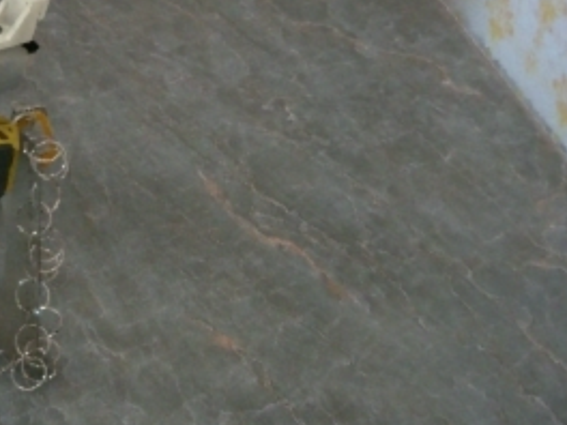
the spot at x=222, y=402 z-depth (metres)	0.72
d(the metal keyring holder at pixel x=16, y=297, the spot at x=86, y=239) (metres)	0.13
farthest of the spot at x=464, y=123 and the spot at x=248, y=402	spot at x=464, y=123
the spot at x=364, y=222 farther than the metal keyring holder at pixel x=16, y=297 by (metres)	0.18
